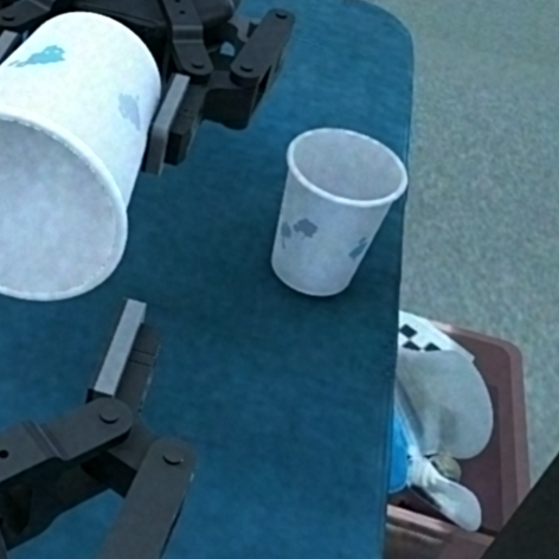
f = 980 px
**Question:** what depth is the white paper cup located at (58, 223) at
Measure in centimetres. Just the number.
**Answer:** 34.3

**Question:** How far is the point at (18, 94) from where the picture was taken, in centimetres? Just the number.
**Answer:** 28.8

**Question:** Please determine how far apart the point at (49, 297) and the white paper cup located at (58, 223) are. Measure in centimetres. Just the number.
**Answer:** 3.7

